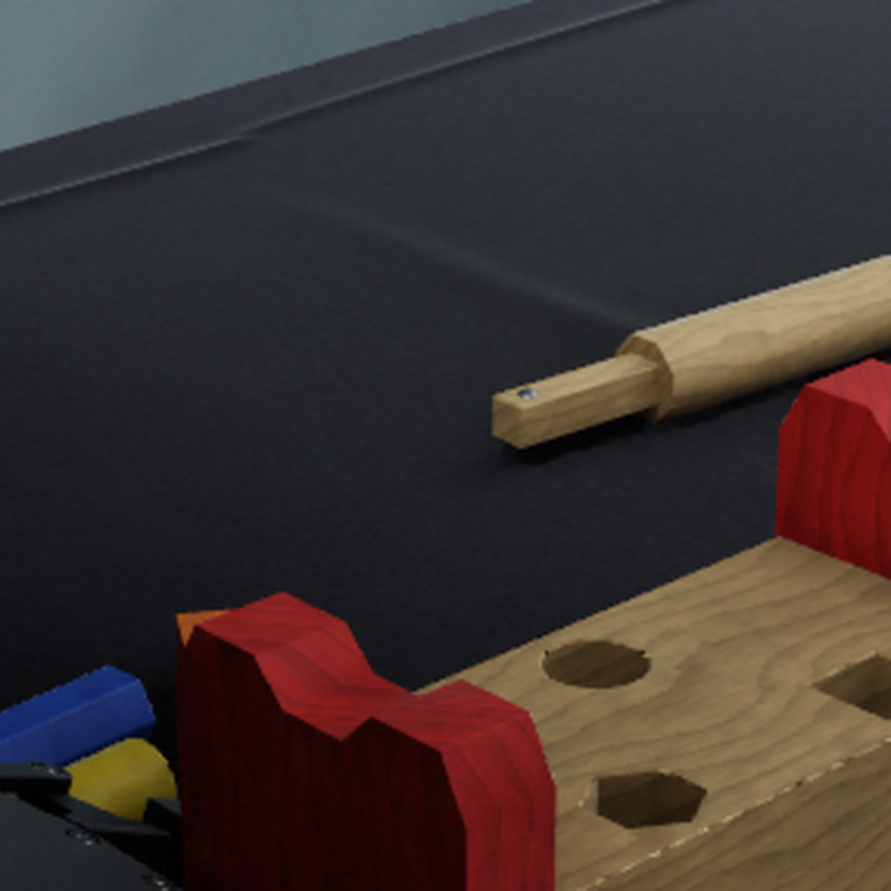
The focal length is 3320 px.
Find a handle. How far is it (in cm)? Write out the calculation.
Pixel: (702, 350)
Edges: (714, 308), (742, 395)
Apparent span = sqrt((742 - 714)**2 + (395 - 308)**2) = 91 px
Actual span ~ 2.0 cm
Distance = focal length * actual span / apparent span = 3320 * 2.0 / 91 = 73.0 cm
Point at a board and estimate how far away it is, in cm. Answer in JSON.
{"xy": [721, 758], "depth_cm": 47.0}
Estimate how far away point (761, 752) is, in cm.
47.1
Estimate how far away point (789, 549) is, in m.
0.531
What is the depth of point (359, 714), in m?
0.441
